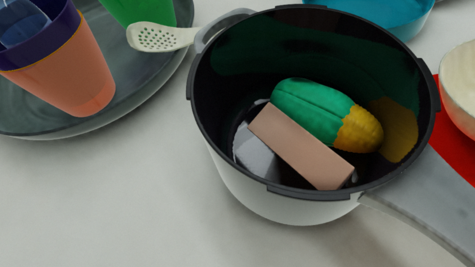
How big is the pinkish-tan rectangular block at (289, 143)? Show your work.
Real size ~ 4.7 cm
Edges: (255, 116), (343, 184)
Apparent size = sqrt((343 - 255)**2 + (184 - 116)**2) = 111 px
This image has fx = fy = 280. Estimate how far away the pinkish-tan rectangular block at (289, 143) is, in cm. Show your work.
Depth = focal length * real size / apparent size = 280 * 4.7 / 111 = 11.9 cm
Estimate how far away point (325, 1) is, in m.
0.300
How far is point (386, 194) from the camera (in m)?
0.110
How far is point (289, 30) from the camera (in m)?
0.183
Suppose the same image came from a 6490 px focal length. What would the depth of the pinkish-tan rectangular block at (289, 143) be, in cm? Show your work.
Depth = focal length * real size / apparent size = 6490 * 4.7 / 111 = 274.8 cm
